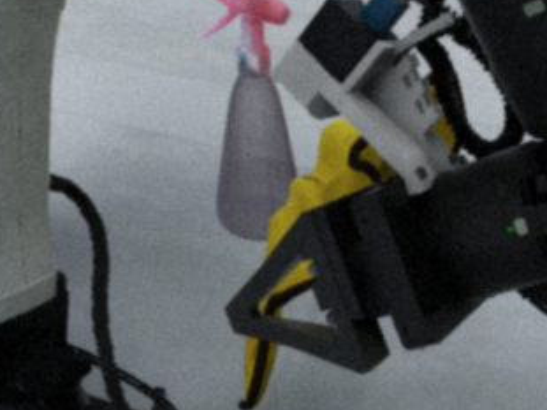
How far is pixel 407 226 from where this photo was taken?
32.0 centimetres

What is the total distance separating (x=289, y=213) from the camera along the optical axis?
510mm

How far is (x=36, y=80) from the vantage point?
17.33 inches

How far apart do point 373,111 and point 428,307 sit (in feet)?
0.288

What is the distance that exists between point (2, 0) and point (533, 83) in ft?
0.827

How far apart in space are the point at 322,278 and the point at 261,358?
0.457ft

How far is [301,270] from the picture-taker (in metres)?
0.428

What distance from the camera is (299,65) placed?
357 mm

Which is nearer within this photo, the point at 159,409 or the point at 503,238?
the point at 503,238

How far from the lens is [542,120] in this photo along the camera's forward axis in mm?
278

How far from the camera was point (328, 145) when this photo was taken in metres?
0.505

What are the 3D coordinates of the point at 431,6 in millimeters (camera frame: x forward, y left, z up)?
(332, -65, 81)

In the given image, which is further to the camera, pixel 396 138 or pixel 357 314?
pixel 396 138

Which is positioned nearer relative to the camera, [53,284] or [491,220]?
[491,220]

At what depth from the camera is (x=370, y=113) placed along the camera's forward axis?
13.54 inches

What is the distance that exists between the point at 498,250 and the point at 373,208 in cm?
5.2

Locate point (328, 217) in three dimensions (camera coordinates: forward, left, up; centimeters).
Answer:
(31.5, -2.1, -0.5)

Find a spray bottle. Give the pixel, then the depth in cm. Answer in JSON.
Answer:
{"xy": [261, 169], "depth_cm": 77.7}
